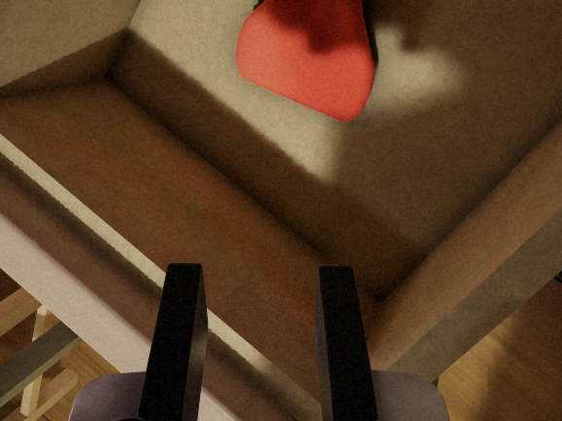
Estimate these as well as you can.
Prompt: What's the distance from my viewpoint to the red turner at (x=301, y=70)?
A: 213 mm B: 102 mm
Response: A

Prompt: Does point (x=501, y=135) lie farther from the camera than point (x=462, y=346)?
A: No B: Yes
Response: B

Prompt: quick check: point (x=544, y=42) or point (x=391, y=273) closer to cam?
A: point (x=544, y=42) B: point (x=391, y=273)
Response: A

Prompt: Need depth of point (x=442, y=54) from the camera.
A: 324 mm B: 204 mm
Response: B

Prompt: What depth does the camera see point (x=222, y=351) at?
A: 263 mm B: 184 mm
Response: B

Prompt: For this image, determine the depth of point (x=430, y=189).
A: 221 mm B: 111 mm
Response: A

